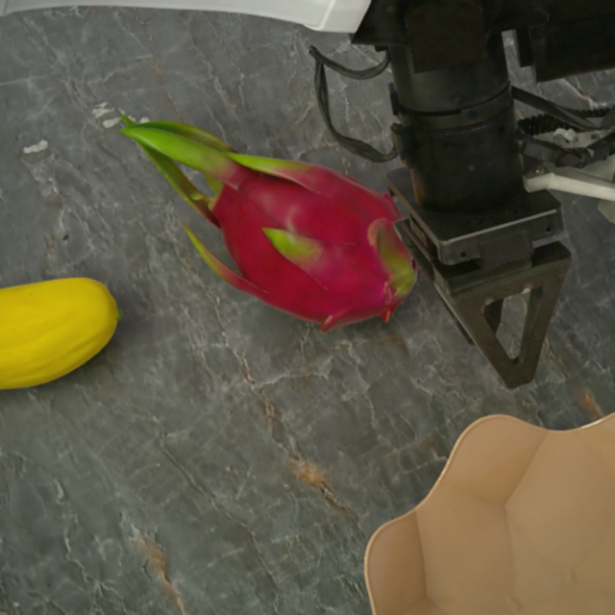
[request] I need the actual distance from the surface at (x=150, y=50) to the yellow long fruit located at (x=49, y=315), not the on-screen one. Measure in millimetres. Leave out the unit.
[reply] 231
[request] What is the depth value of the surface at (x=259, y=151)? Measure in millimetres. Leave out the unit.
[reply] 1240
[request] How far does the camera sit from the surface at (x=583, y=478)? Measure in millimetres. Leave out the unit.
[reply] 1105
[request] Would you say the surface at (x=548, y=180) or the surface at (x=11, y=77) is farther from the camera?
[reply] surface at (x=11, y=77)
